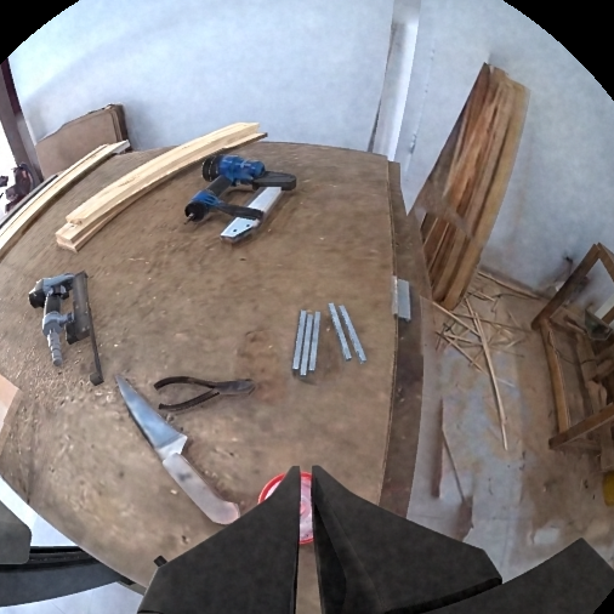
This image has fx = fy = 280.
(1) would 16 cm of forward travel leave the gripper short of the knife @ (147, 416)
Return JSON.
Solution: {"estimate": true}
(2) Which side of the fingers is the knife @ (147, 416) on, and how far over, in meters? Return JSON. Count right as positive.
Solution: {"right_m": -0.216}
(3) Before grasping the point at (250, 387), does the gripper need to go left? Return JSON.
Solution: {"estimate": true}
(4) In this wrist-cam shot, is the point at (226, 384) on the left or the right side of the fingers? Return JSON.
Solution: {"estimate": "left"}
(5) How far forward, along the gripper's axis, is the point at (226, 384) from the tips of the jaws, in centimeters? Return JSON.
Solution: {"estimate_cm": 28.6}
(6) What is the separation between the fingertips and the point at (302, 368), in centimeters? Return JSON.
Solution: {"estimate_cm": 31.0}
